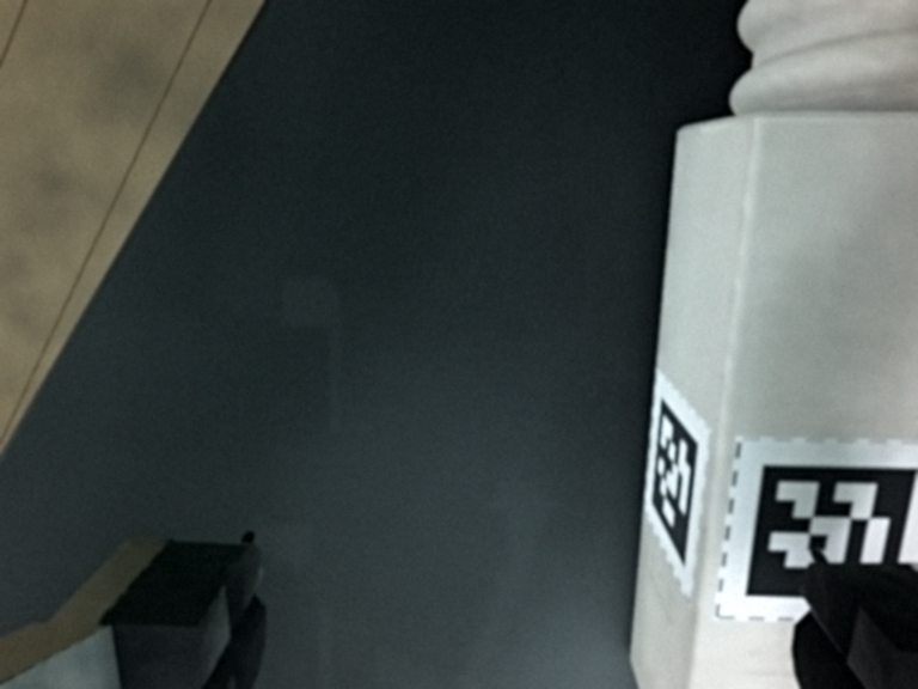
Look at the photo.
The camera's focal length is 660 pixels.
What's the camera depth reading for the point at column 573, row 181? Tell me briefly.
Depth: 10.8 cm.

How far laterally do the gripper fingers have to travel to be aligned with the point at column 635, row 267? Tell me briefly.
2.0 cm to the right, roughly.

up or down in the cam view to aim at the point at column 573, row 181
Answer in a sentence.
Go up to aim at the point at column 573, row 181.

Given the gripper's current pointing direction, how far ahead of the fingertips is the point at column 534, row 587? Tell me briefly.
It's 4.2 cm.

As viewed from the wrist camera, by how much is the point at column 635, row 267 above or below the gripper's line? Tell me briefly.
Moving 3.4 cm up aligns it.

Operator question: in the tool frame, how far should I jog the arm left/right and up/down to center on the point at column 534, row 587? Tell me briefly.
It's 0.5 cm to the right and 2.8 cm down.

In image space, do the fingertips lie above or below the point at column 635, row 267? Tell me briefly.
In the image, the fingertips are below the point at column 635, row 267.

